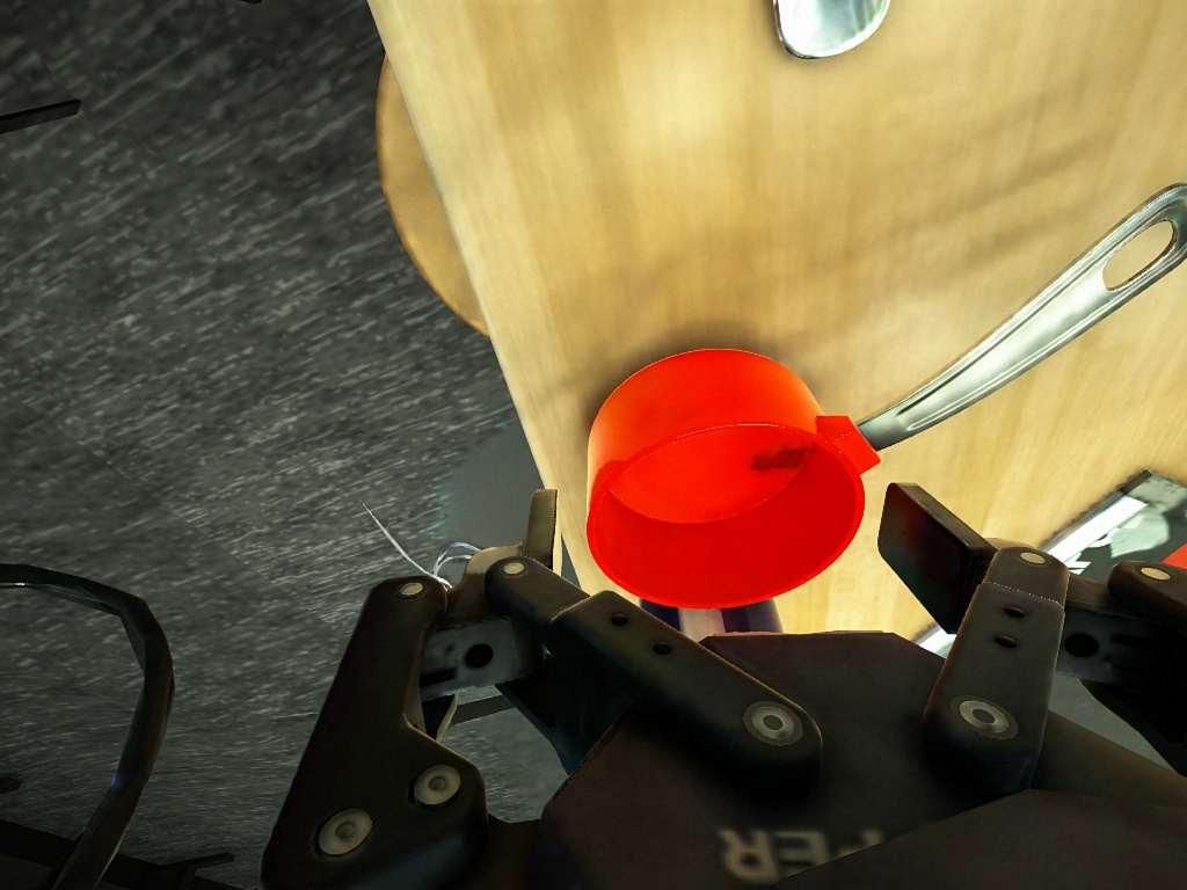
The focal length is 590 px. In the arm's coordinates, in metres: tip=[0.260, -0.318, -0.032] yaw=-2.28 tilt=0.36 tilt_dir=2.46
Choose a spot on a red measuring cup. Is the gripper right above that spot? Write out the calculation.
Red measuring cup: at (697, 458)
Spot straight below the gripper: (703, 462)
Gap right in the image ≈ -0.003 m
Gap up in the image ≈ 0.002 m
Image right, in the arm's axes = (cos(yaw), sin(yaw)) = (cos(-2.28), sin(-2.28)) = (-0.651, -0.759)
Image up, in the arm's axes = (-sin(yaw), cos(yaw)) = (0.759, -0.651)
Move = gap right × image right + gap up × image up = -0.003 × (-0.651, -0.759) + 0.002 × (0.759, -0.651) = (0.003, 0.001) m
Target = tip + move = (0.260, -0.318) + (0.003, 0.001) = (0.263, -0.317) m
Distance to move = √(0.003² + 0.001²) = 0.003 m
Lined up (within 0.02 m)? 0.003 < 0.02, so yes
